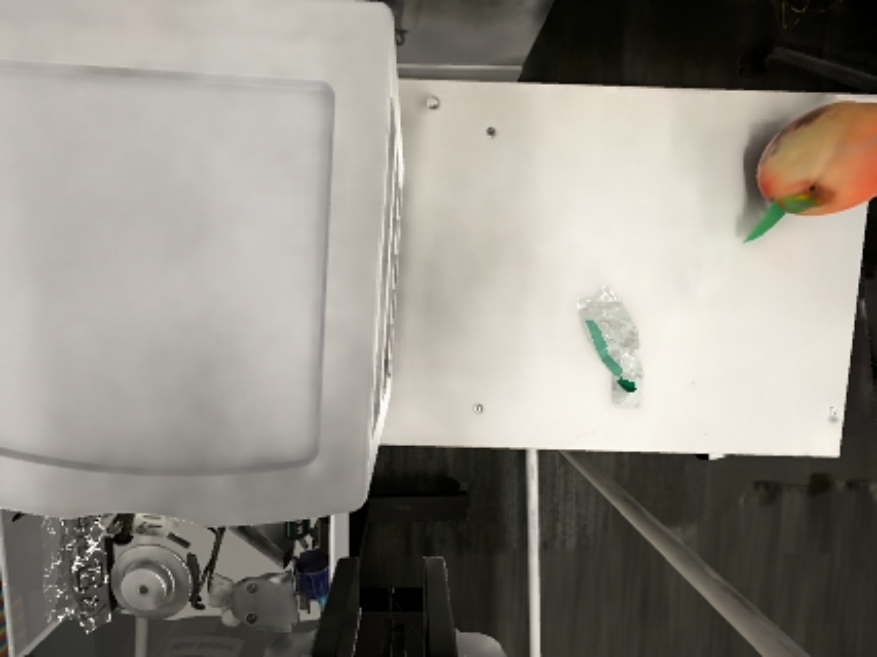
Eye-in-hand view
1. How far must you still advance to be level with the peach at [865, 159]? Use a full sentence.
The gripper's remaining advance to be level with the peach is 14 cm.
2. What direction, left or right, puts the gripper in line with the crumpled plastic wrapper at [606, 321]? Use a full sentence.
The side of the gripper that the crumpled plastic wrapper is on is the right.
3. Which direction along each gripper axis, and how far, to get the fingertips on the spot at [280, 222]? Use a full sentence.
The gripper-frame move from the fingertips to the spot at [280, 222] is 4 cm left, 12 cm up and 3 cm forward.
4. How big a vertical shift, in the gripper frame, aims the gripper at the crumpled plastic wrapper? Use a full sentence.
From the hand camera's perspective, the crumpled plastic wrapper is offset from the gripper centerline by 7 cm up.
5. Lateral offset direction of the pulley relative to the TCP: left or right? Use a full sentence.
Relative to my fingers, the pulley is on my left.
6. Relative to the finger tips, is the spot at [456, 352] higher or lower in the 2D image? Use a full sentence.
The spot at [456, 352] is higher in the 2D image.
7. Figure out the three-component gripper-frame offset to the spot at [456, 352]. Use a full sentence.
Relative to the gripper's fingertips, the spot at [456, 352] is positioned 4 cm right, 5 cm up and 20 cm forward.
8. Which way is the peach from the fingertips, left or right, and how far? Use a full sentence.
The lateral move that lines the hand up with the peach is 29 cm right.
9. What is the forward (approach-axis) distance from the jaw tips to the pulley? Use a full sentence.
Measured along the approach axis, the fingertips are short of the pulley by 7 cm.
